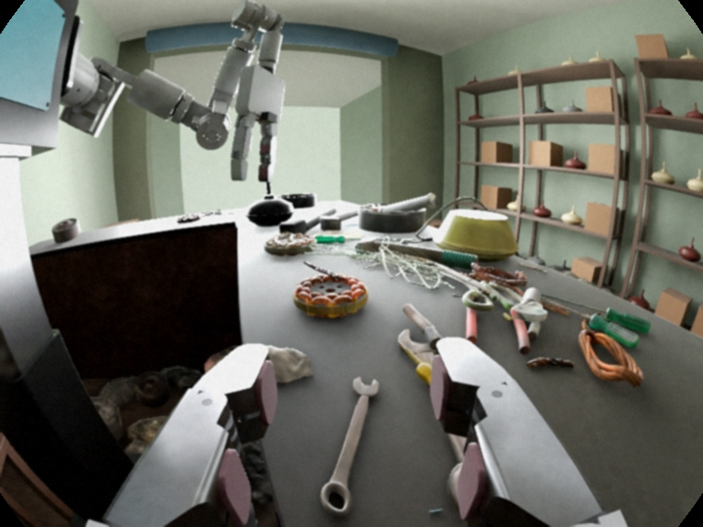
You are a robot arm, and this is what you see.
**Question:** how about the orange copper motor stator seen at (329, 302), is it farther than 0.9 m from the camera
Answer yes or no.
**Answer:** no

**Question:** Range to the yellow screwdriver seen at (421, 370), in m?
**Answer:** approx. 0.249 m

**Question:** Based on this photo, what's the distance between the orange copper coil seen at (601, 371) and pixel (525, 332), in m?
**Answer:** approx. 0.110 m

**Question:** How far is the green screwdriver seen at (614, 316) from me, looking through this camera, in m?
**Answer:** approx. 0.309 m

**Question:** Any idea how far pixel (116, 475) is from the green screwdriver seen at (614, 316), in m?
**Answer:** approx. 0.861 m

**Question:** distance camera the orange copper coil seen at (601, 371)
(Unit: m)
**Answer:** approx. 0.209 m

**Question:** How far from the camera would you say the yellow green round housing seen at (479, 232) is, in m?
**Answer:** approx. 0.585 m

**Question:** Which is nearer to the camera, would you say: pixel (116, 475) or pixel (222, 112)?
**Answer:** pixel (116, 475)

